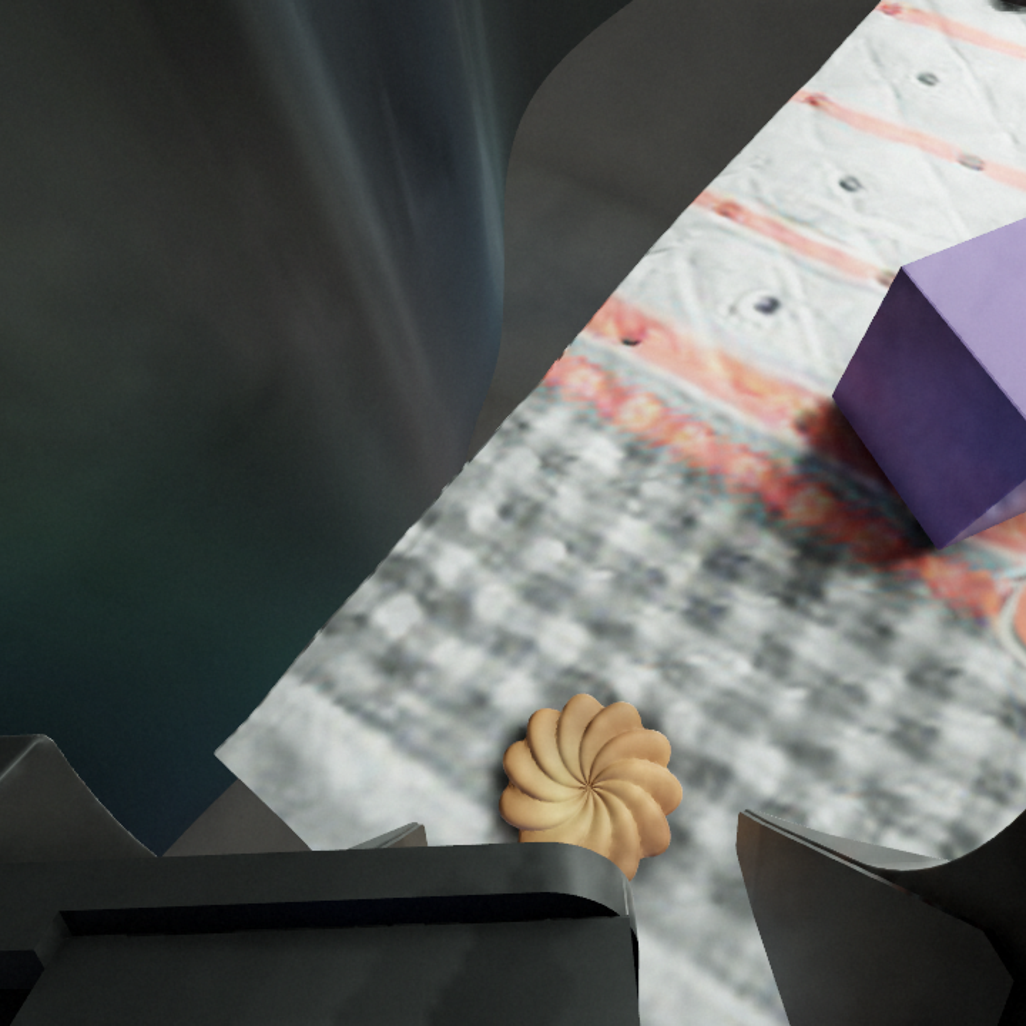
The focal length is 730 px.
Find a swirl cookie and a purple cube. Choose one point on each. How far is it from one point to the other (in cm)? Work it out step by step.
Swirl cookie: at (563, 771), depth: about 18.9 cm
Purple cube: at (959, 358), depth: about 17.6 cm
Offset in the image plane: about 14.2 cm
Depth offset = 18.9 - 17.6 = 1.3 cm
Total distance = sqrt(offset in the image plane^2 + depth offset^2) = sqrt(14.2^2 + 1.3^2) = 14.3 cm
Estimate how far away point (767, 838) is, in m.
0.13
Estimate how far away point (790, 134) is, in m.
0.29
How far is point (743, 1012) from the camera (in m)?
0.17
